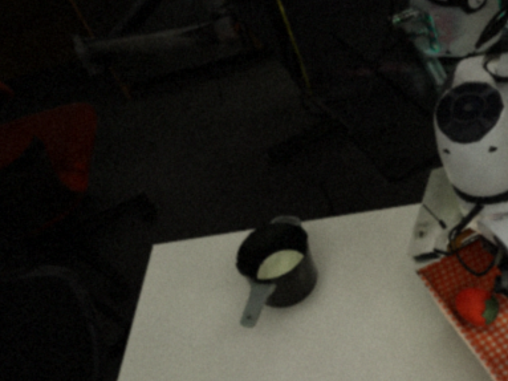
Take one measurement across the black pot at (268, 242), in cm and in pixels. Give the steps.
Actual span ≈ 13.0 cm
Edges: (250, 233), (288, 307)
Span in pixels = √((288 - 250)² + (307 - 233)²) = 83 px
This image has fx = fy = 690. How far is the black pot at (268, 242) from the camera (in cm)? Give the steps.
Distance from the camera = focal length · actual span / span in pixels = 690 · 13.0 / 83 = 108.1 cm
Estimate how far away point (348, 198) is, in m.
2.273
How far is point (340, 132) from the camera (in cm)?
252.8
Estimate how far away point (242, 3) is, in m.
1.799
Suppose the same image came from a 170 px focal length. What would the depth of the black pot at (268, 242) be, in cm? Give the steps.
Distance from the camera = focal length · actual span / span in pixels = 170 · 13.0 / 83 = 26.6 cm
